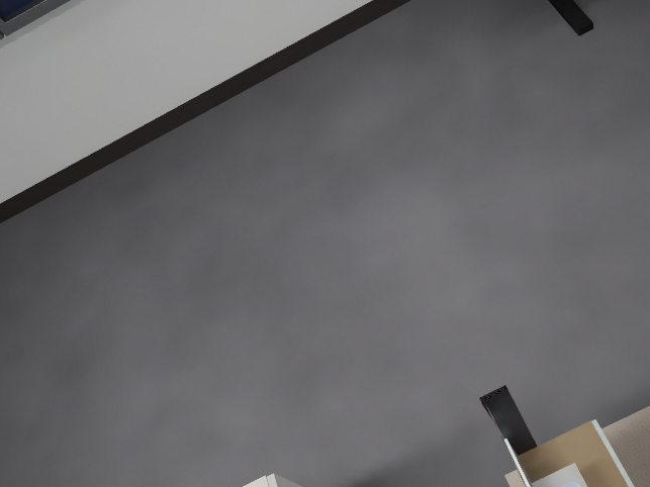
1. I'm trying to figure out if point x=341, y=465 or point x=231, y=379 is closer to the camera. Which?
Point x=341, y=465.
2. I'm trying to figure out if point x=607, y=370 or point x=201, y=437 is closer to the camera. Which?
Point x=607, y=370.
3. I'm trying to figure out if point x=455, y=388 or point x=221, y=395 is closer to the camera. Which?
Point x=455, y=388.
